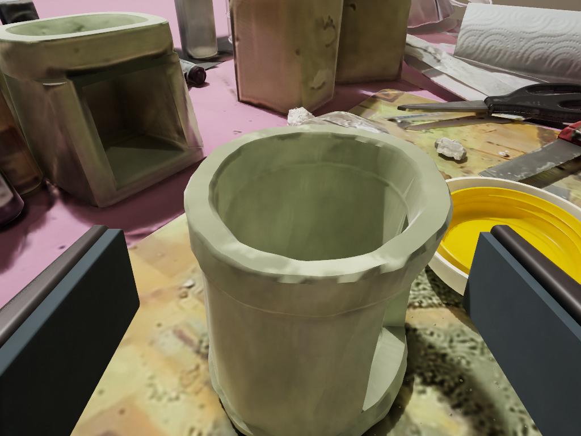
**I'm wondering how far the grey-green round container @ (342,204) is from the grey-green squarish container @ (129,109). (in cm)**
20.2 centimeters

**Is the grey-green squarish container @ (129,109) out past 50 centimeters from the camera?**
no

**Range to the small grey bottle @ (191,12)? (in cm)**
41.1 centimeters

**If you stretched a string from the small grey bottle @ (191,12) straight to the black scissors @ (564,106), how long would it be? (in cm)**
37.4 centimeters

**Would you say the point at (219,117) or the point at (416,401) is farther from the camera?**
the point at (219,117)

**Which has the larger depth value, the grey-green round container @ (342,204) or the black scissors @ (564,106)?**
the black scissors

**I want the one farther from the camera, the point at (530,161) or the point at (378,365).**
the point at (530,161)

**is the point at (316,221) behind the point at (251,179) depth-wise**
yes

